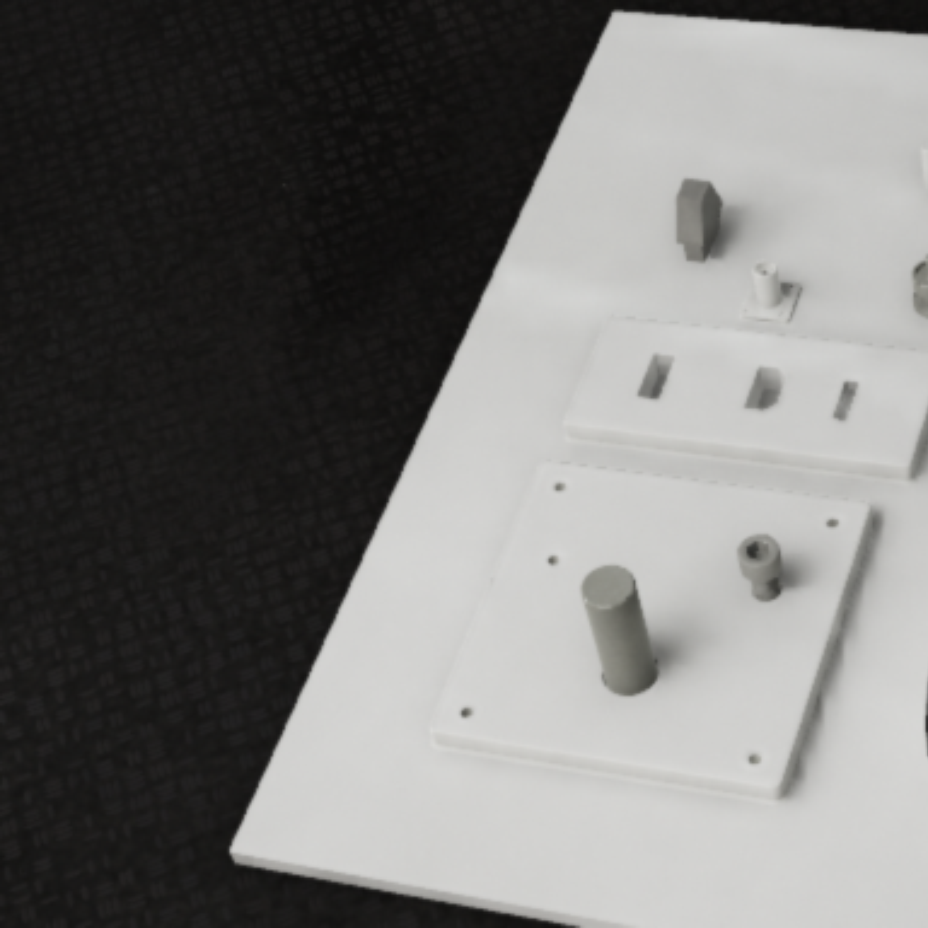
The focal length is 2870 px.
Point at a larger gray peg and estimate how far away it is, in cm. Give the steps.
Pixel: (612, 619)
Edges: (592, 637), (645, 623)
Size in the image = √((645 - 592)² + (637 - 623)²) = 55 px
Physical size ≈ 1.6 cm
Distance from the camera = focal length · physical size / size in the image = 2870 · 1.6 / 55 = 83.5 cm
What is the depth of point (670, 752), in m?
0.841
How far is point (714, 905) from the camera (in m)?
0.813
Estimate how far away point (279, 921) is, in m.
0.842
